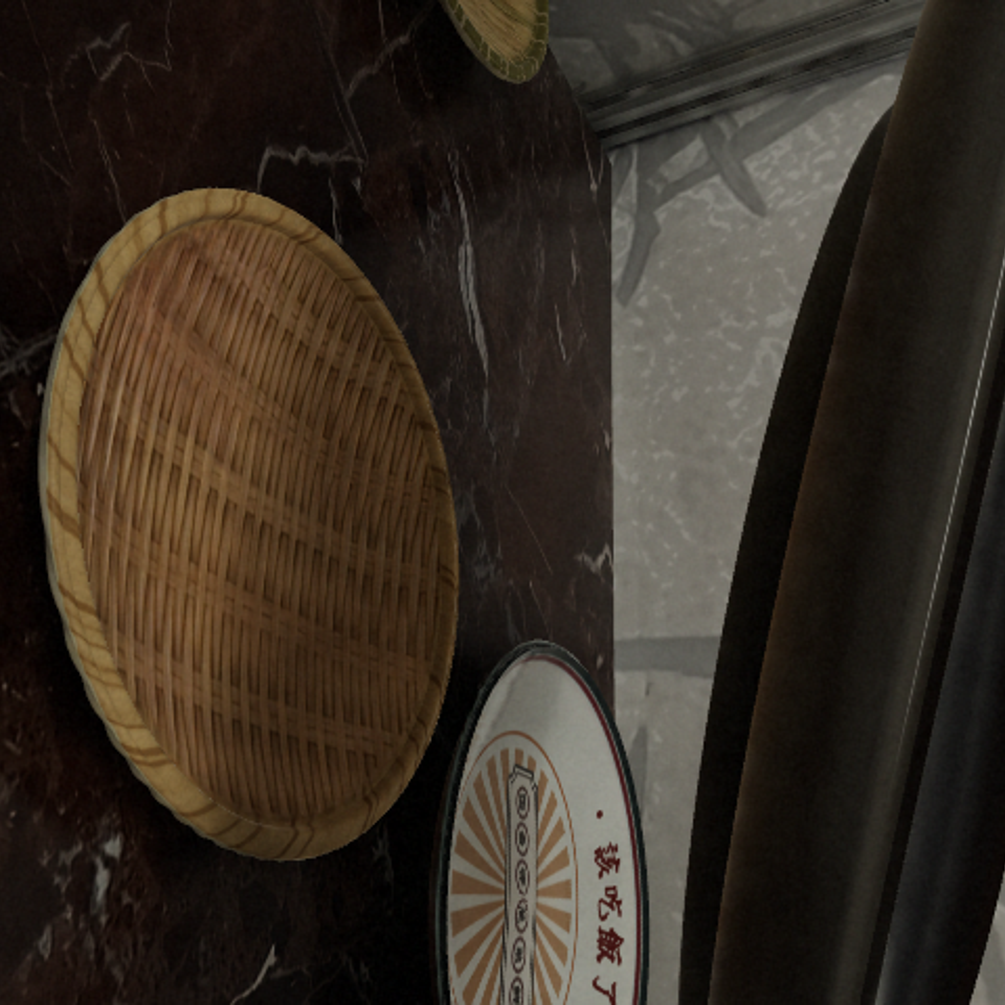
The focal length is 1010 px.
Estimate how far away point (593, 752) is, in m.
0.46
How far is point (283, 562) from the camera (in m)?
0.29
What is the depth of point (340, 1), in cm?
38.3
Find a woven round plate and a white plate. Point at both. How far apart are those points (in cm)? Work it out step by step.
Woven round plate: at (195, 380), depth ≈ 26.4 cm
White plate: at (541, 939), depth ≈ 40.6 cm
Gap across the image ≈ 23.7 cm
Depth gap = 40.6 − 26.4 = 14.2 cm
Total distance = √(gap across the image² + depth gap²) = √(23.7² + 14.2²) = 27.6 cm
